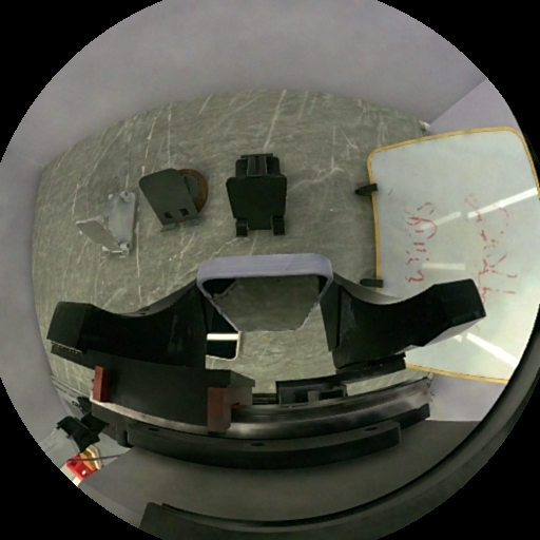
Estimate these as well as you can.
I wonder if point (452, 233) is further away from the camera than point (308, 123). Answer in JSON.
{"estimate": false}
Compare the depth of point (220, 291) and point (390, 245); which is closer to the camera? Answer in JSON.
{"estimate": "point (220, 291)"}
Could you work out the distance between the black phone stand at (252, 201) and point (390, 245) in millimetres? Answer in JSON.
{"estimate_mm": 210}
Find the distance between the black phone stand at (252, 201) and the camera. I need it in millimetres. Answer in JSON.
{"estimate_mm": 235}
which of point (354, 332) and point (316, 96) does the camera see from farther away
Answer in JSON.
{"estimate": "point (316, 96)"}
